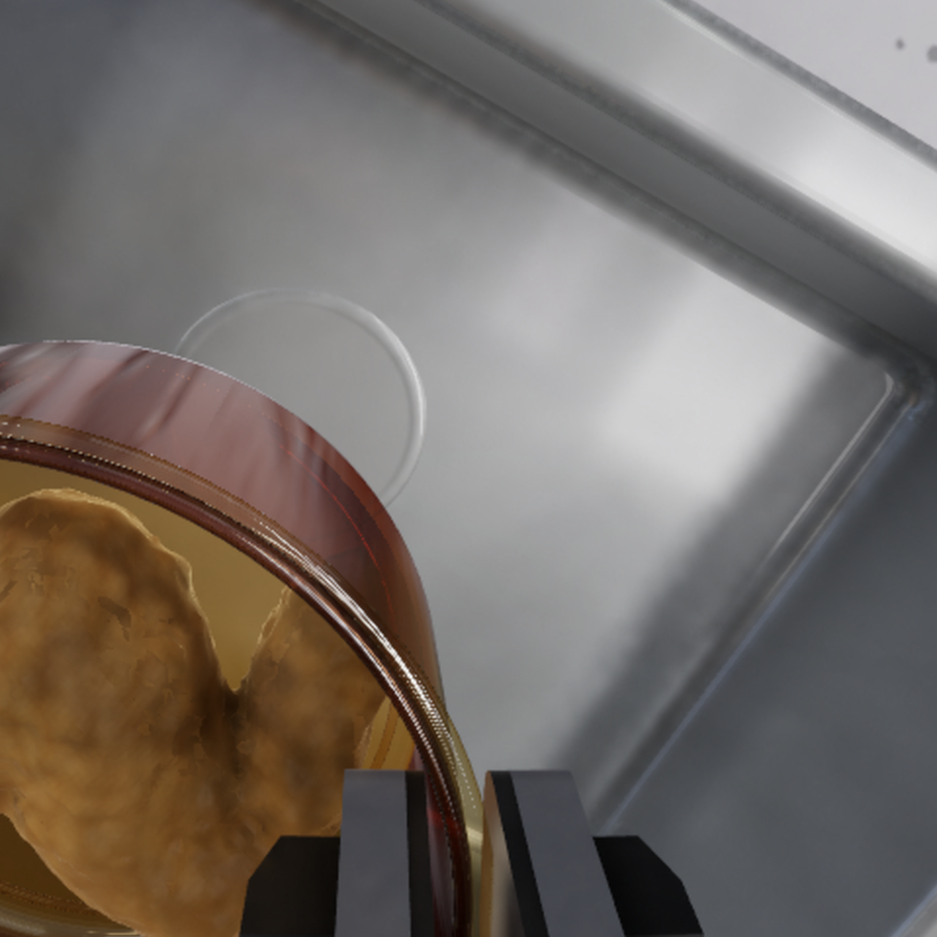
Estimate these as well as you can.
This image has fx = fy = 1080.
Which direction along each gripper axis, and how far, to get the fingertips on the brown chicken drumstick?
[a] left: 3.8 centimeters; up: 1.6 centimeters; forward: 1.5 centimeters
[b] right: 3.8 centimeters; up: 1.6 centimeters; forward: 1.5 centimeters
[a]
